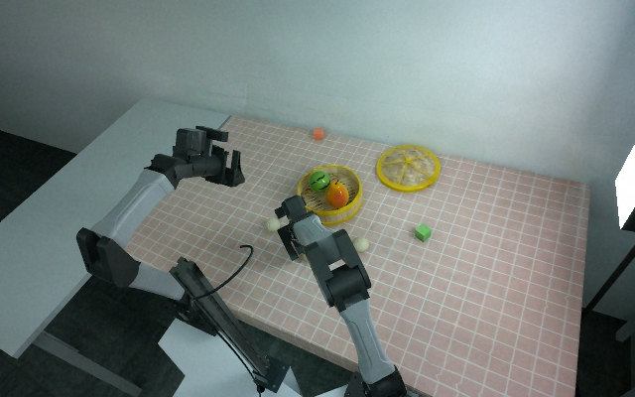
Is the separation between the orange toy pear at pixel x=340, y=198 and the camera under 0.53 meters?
No.

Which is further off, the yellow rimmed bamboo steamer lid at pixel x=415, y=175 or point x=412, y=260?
The yellow rimmed bamboo steamer lid at pixel x=415, y=175.

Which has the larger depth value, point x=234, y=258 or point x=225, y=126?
Point x=225, y=126.

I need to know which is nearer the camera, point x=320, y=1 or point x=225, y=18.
Point x=320, y=1.

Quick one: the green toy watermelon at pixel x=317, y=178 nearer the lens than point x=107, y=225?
No.

